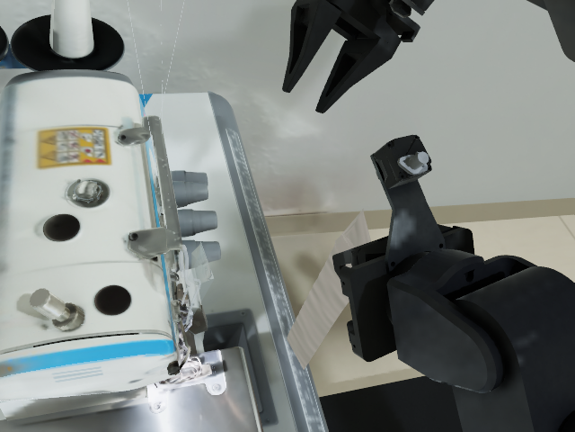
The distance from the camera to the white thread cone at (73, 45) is 661 millimetres.
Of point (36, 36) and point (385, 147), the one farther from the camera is point (36, 36).
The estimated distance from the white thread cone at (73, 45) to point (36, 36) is 65 millimetres.
